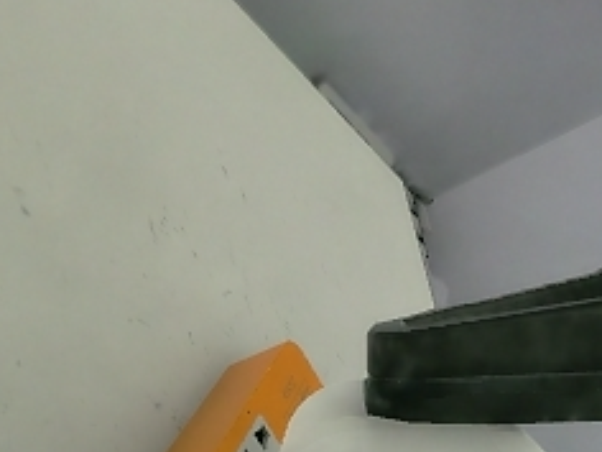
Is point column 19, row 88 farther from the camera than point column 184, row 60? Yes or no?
no
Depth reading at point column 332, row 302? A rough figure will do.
about 56 cm
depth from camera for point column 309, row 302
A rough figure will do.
about 53 cm
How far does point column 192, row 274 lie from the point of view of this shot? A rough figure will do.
about 43 cm
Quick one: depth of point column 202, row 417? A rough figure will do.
about 37 cm
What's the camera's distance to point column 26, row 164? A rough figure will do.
about 36 cm
